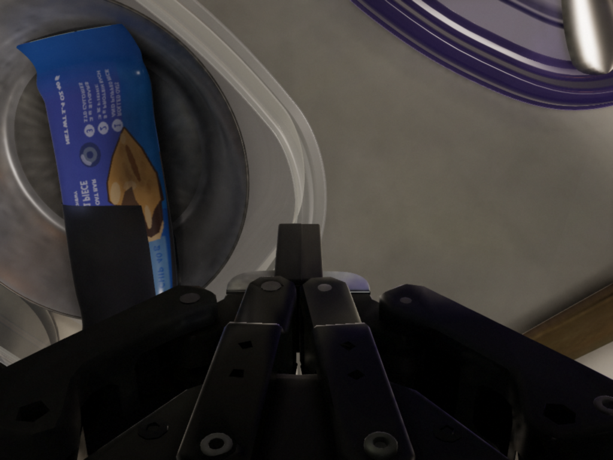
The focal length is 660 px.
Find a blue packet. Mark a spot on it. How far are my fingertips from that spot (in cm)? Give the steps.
Where the fingertips would meet: pixel (300, 254), depth ≈ 20.0 cm
Blue packet: pixel (105, 67), depth ≈ 25.4 cm
Forward = object depth - fingertip depth = 25.4 - 20.0 = 5.4 cm
Right of the fingertips ≈ -7.6 cm
Down from the fingertips ≈ -7.0 cm
Total distance = √(forward² + right² + down²) = √(5.4² + (-7.6)² + (-7.0)²) = 11.7 cm
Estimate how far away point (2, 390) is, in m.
0.119
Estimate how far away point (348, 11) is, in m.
0.247
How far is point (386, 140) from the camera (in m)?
0.265
